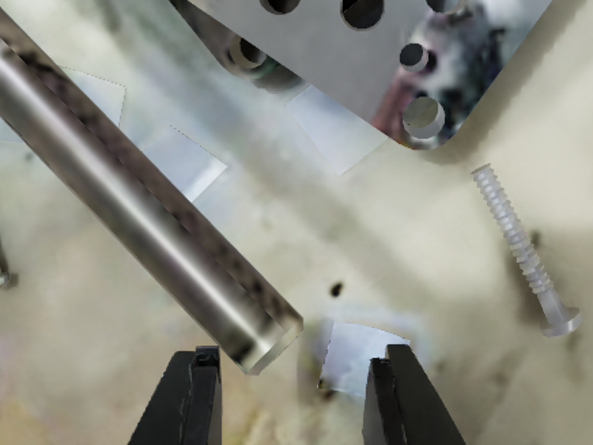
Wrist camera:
**Question:** Of the spot at pixel (21, 66) and the square stator plate at pixel (370, 71), which sits deeper in the scene? Use a full sentence.
**Answer:** Given the spot at pixel (21, 66) and the square stator plate at pixel (370, 71), the farther one from the lens is the square stator plate at pixel (370, 71).

**Question:** i need the depth for the spot at pixel (569, 215)
Use a full sentence.
**Answer:** In this image, the depth of the spot at pixel (569, 215) is roughly 15.5 cm.

**Question:** Please tell me the depth of the spot at pixel (91, 398) as seen from the camera. Use a full sentence.
**Answer:** The spot at pixel (91, 398) appears at a camera distance of 16.9 cm.

**Question:** Let me know the depth of the spot at pixel (244, 430). Use a full sentence.
**Answer:** The spot at pixel (244, 430) lies at roughly 16.9 cm from the camera.

**Question:** Report the depth value at the spot at pixel (464, 406). Use a full sentence.
**Answer:** The camera sees the spot at pixel (464, 406) at a depth of 16.4 cm.

